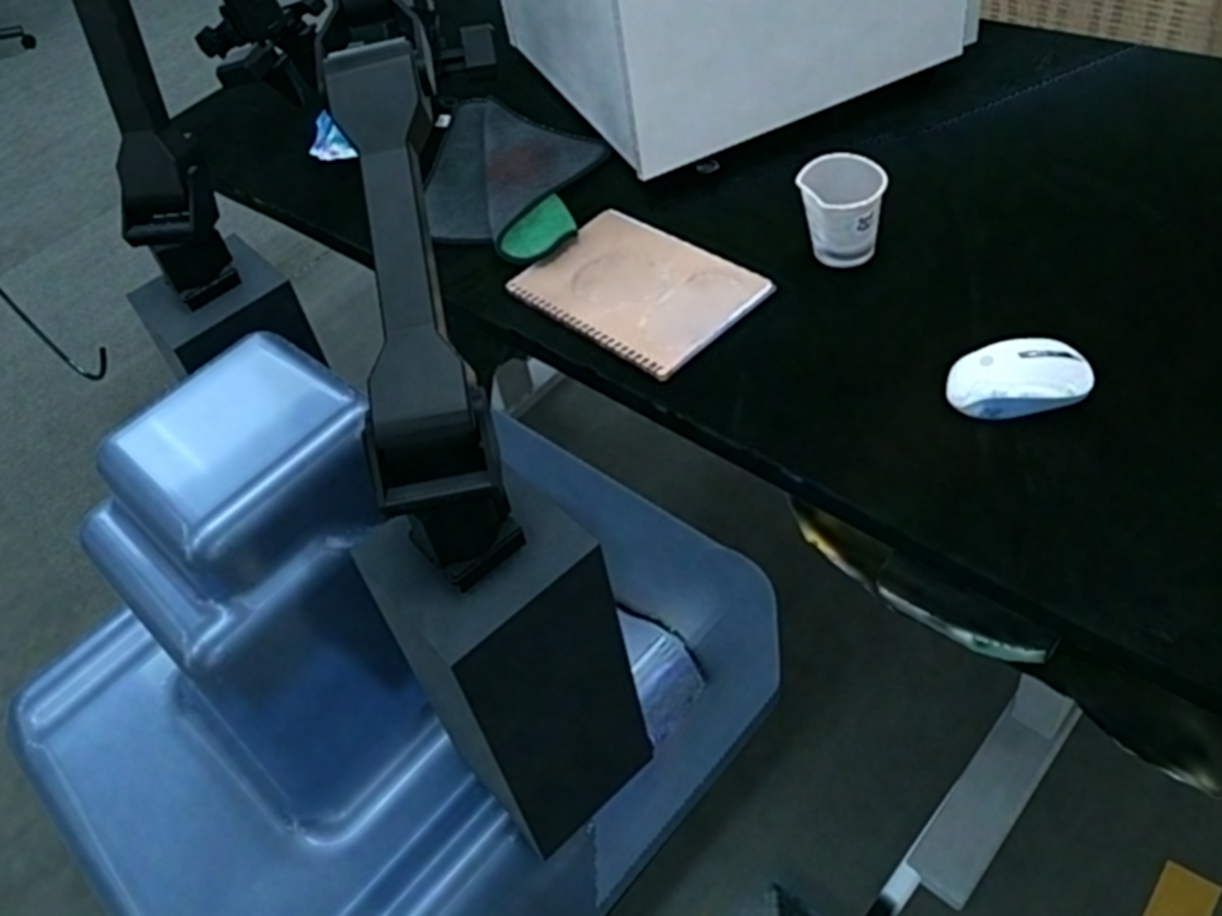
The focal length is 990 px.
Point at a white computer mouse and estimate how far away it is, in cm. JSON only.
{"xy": [1008, 384], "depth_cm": 72.3}
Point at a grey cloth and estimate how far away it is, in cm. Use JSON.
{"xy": [481, 154], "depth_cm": 115.9}
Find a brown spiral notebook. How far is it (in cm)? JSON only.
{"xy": [619, 271], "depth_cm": 94.4}
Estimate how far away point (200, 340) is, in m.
1.03
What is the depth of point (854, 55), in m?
1.00
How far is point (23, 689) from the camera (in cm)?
115.5
